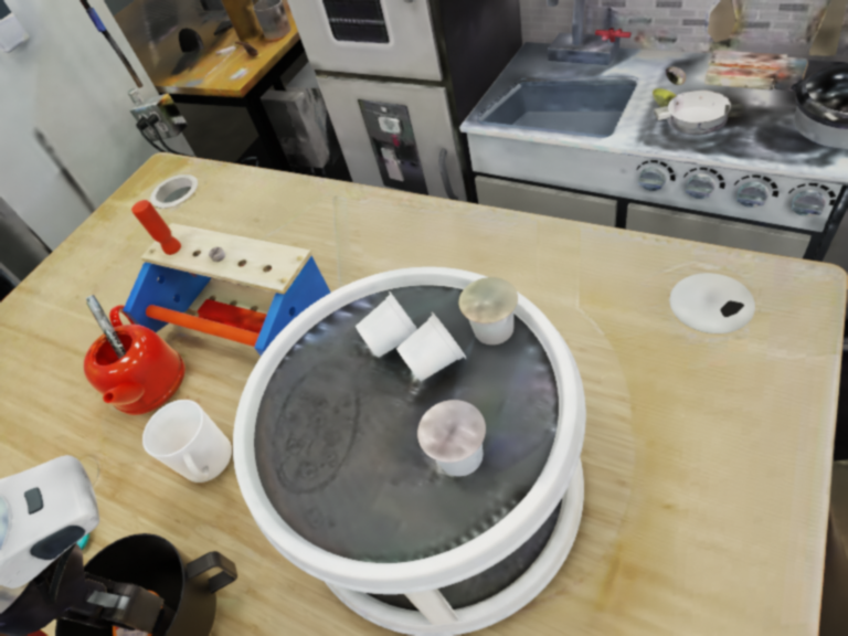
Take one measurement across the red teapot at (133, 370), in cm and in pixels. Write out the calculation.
True size: about 12.2 cm
Endpoints: (97, 339), (168, 400)
Apparent size = sqrt((168 - 97)^2 + (400 - 339)^2) = 94 px
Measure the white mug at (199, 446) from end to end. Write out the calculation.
True size: about 10.4 cm
Endpoints: (152, 415), (226, 464)
Apparent size = sqrt((226 - 152)^2 + (464 - 415)^2) = 89 px
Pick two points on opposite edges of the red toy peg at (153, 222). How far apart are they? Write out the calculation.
True size: about 8.3 cm
Endpoints: (137, 202), (177, 252)
Apparent size = sqrt((177 - 137)^2 + (252 - 202)^2) = 64 px
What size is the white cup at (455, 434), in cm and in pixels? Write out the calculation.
True size: about 5.7 cm
Endpoints: (429, 409), (481, 460)
Apparent size = sqrt((481 - 429)^2 + (460 - 409)^2) = 73 px
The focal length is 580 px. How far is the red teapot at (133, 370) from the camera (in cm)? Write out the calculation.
Distance = focal length * true size / apparent size = 580 * 12.2 / 94 = 75.3 cm
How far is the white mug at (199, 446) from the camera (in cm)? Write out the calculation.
Distance = focal length * true size / apparent size = 580 * 10.4 / 89 = 67.8 cm
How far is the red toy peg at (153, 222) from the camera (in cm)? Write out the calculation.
Distance = focal length * true size / apparent size = 580 * 8.3 / 64 = 75.2 cm
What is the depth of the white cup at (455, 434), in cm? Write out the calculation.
Distance = focal length * true size / apparent size = 580 * 5.7 / 73 = 45.3 cm
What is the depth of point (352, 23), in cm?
95.9
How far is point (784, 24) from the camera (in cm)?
92.0
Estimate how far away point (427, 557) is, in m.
0.424
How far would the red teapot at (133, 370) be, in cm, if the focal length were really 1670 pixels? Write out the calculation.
Distance = focal length * true size / apparent size = 1670 * 12.2 / 94 = 216.7 cm
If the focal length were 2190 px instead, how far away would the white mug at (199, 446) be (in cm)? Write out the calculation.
Distance = focal length * true size / apparent size = 2190 * 10.4 / 89 = 255.9 cm
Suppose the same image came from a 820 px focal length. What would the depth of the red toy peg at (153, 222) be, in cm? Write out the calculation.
Distance = focal length * true size / apparent size = 820 * 8.3 / 64 = 106.3 cm
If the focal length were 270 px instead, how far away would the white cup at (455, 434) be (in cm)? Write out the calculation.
Distance = focal length * true size / apparent size = 270 * 5.7 / 73 = 21.1 cm
